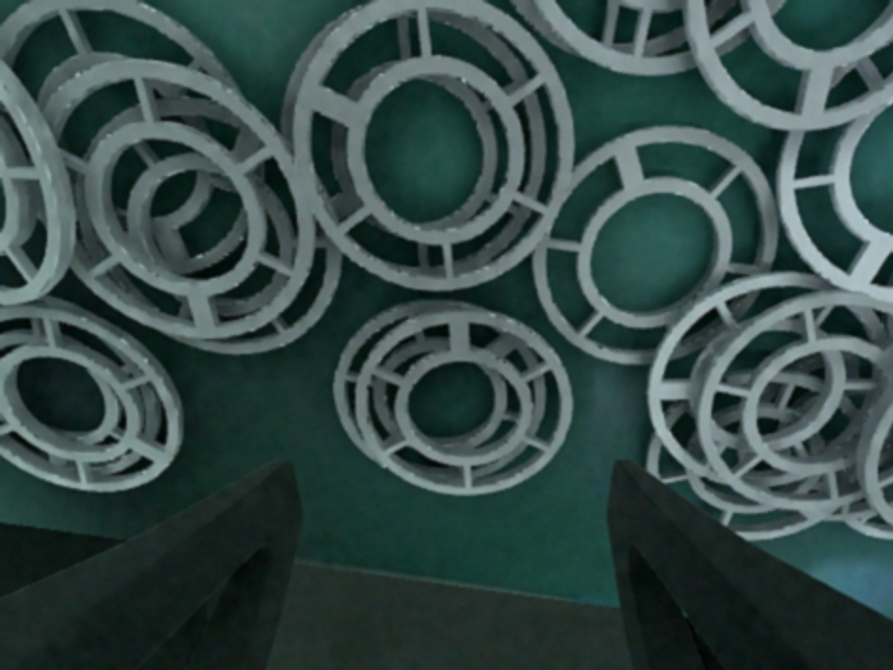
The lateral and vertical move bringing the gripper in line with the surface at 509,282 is eleven millimetres to the right and twenty-five millimetres up.
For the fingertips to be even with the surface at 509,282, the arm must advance forty-one millimetres.
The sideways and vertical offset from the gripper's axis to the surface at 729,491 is seventy-five millimetres to the right and thirty-seven millimetres down.
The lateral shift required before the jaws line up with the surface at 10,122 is eighty-nine millimetres to the left.
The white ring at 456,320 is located thirty-seven millimetres from the end effector's fingertips.
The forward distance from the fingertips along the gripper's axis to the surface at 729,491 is forty millimetres.
